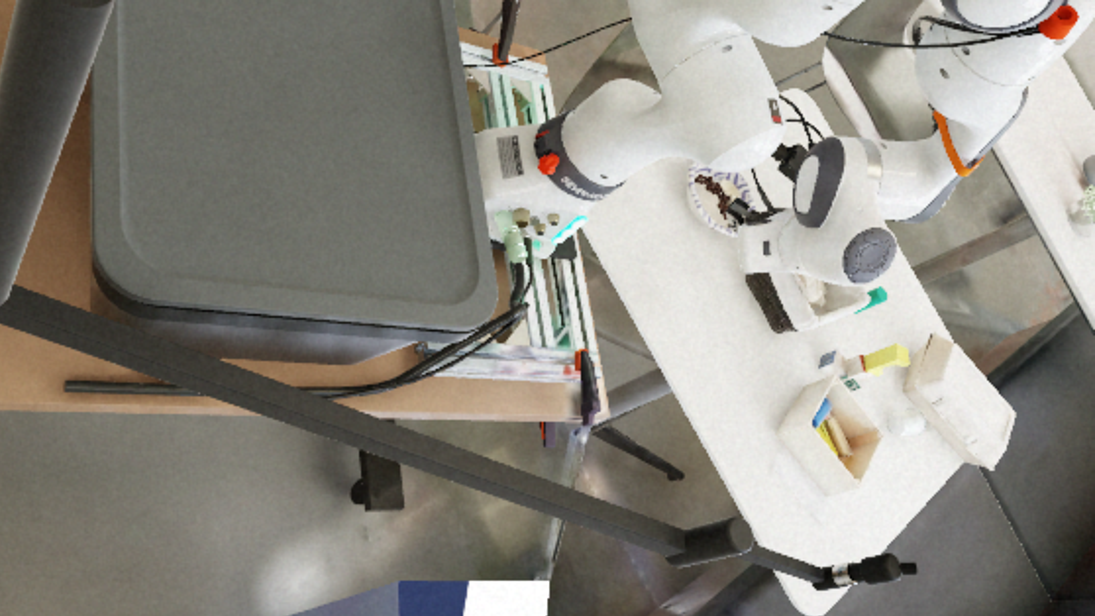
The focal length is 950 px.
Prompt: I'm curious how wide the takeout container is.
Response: I'd say 13 centimetres.

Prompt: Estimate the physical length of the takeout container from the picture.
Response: It measures roughly 22 centimetres.

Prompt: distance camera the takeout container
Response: Its depth is about 167 centimetres.

